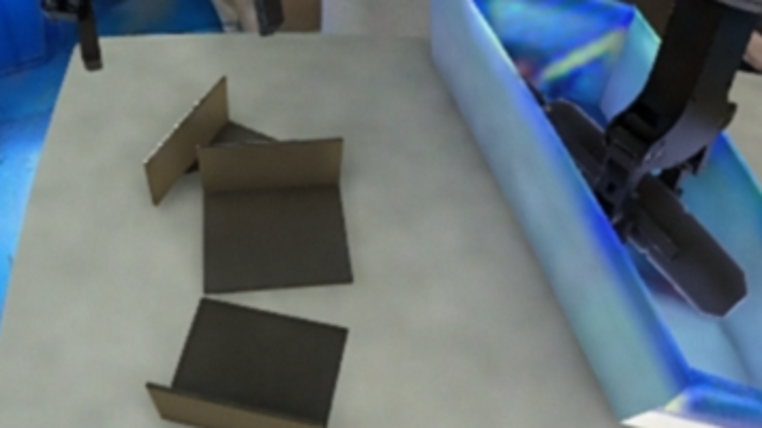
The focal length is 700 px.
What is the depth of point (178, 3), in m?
1.561
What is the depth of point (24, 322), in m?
0.321
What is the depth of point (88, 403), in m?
0.308
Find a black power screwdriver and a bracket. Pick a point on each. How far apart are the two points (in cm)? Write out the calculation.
Black power screwdriver: pixel (681, 262), depth ≈ 36.2 cm
Bracket: pixel (294, 240), depth ≈ 37.6 cm
Gap across the image ≈ 20.9 cm
Depth gap = 37.6 - 36.2 = 1.4 cm
Straight-line distance = sqrt(gap across the image^2 + depth gap^2) = sqrt(20.9^2 + 1.4^2) = 20.9 cm
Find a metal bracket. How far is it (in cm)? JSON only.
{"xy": [247, 362], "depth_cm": 33.6}
